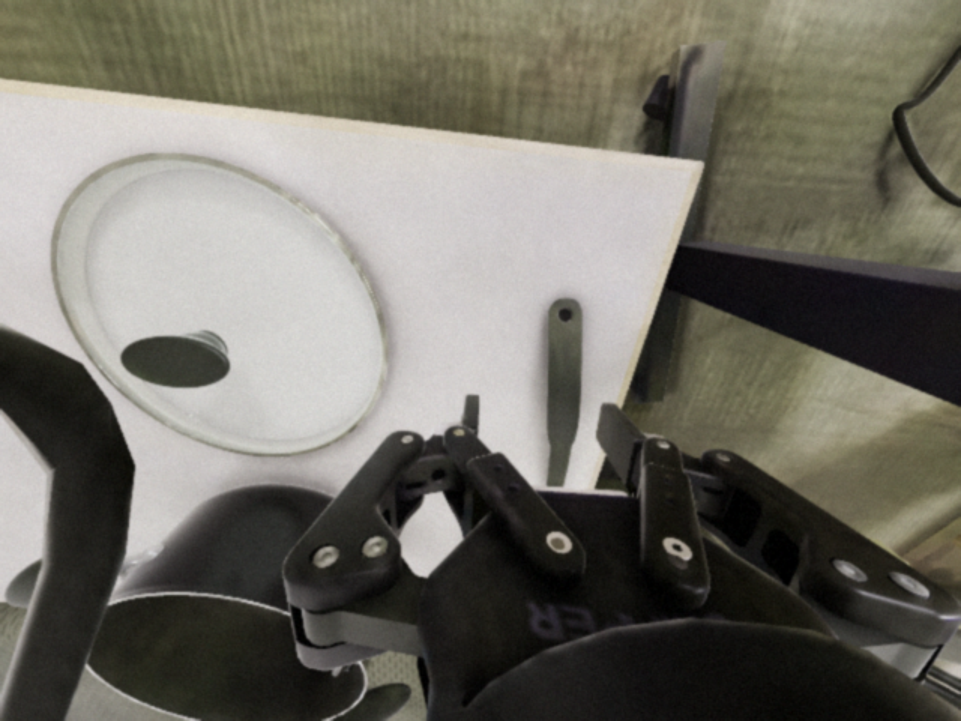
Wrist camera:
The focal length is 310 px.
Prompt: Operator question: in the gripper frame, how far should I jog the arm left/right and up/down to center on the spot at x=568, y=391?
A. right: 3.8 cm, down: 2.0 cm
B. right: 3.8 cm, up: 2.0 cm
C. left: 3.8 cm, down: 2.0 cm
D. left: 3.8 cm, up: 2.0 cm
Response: A

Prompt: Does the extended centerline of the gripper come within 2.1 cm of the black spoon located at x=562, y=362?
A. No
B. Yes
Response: A

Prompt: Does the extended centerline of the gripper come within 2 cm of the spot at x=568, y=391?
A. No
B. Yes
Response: A

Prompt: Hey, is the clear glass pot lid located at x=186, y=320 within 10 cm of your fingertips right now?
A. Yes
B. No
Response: B

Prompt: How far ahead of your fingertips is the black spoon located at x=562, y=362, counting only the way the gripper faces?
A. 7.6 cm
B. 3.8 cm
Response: A

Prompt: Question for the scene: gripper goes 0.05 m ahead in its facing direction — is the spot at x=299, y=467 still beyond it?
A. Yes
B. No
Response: A

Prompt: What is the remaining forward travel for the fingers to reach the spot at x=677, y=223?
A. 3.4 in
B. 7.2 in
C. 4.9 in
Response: A

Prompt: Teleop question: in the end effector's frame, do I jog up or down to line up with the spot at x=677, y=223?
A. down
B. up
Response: B

